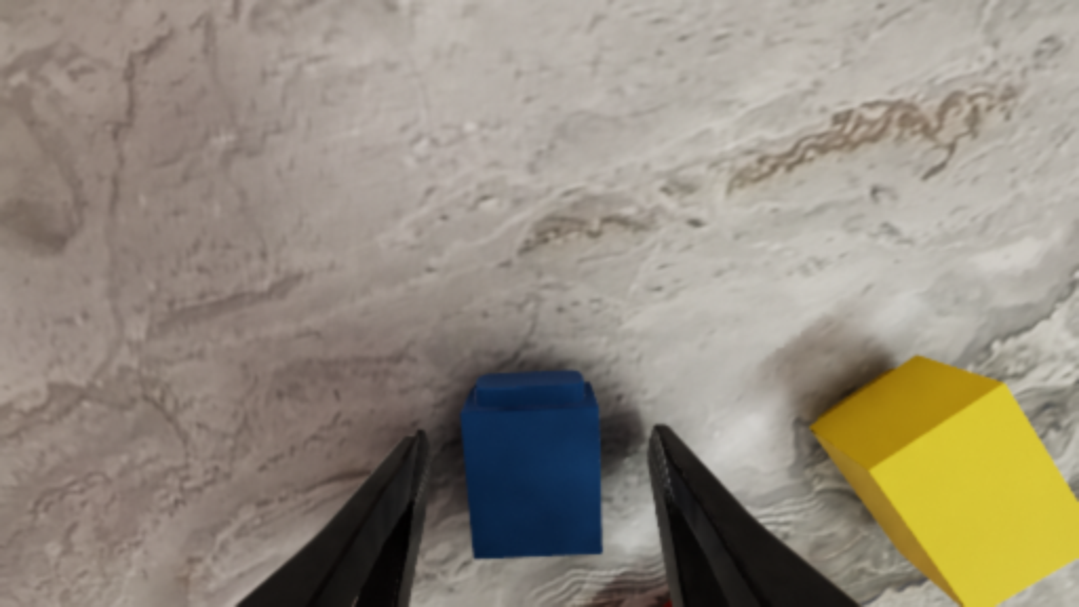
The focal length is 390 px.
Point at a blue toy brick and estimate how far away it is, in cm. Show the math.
Position in the image: (511, 458)
Endpoints: (527, 371), (535, 556)
Span in the image = √((535 − 527)² + (556 − 371)²) = 185 px
Actual span ≈ 4.5 cm
Depth = focal length × actual span / span in the image = 390 × 4.5 / 185 = 9.5 cm
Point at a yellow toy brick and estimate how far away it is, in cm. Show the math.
Position in the image: (907, 435)
Endpoints: (883, 530), (1033, 430)
Span in the image = √((1033 − 883)² + (530 − 430)²) = 180 px
Actual span ≈ 4.0 cm
Depth = focal length × actual span / span in the image = 390 × 4.0 / 180 = 8.7 cm
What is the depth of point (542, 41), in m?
0.092
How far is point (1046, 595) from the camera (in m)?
0.119
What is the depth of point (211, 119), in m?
0.095
